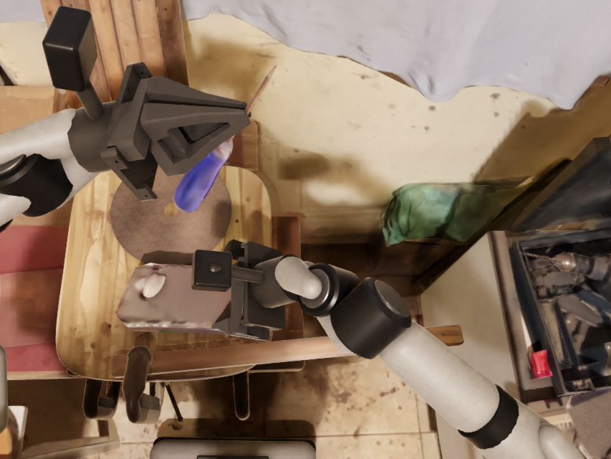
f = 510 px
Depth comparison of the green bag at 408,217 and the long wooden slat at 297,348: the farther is the green bag.
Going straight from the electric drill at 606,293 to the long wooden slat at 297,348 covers 24 in.
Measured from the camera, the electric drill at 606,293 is 37 in away.
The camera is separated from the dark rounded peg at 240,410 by 33 in.
